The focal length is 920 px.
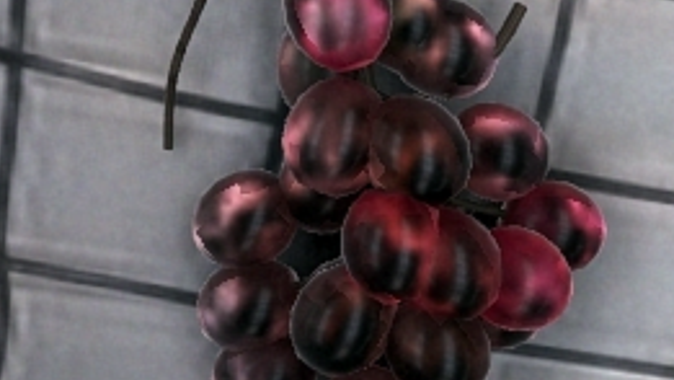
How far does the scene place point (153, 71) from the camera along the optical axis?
17.7cm

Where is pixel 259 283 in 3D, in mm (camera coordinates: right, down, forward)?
(-14, 17, 166)

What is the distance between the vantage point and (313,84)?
159 mm

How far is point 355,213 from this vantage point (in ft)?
0.487

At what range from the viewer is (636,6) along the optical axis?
0.171 metres

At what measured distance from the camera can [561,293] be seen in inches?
5.94

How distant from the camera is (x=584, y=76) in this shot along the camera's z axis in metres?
0.174

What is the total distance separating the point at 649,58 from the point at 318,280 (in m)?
0.076

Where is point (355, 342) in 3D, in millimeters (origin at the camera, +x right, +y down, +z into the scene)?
(3, 25, 149)

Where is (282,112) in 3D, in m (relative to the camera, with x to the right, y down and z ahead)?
(-0.010, -0.014, 0.177)

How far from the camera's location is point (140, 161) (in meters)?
0.179

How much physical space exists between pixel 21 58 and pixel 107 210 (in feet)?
0.103

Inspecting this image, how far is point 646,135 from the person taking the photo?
0.574ft

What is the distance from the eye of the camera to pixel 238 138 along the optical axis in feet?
0.584
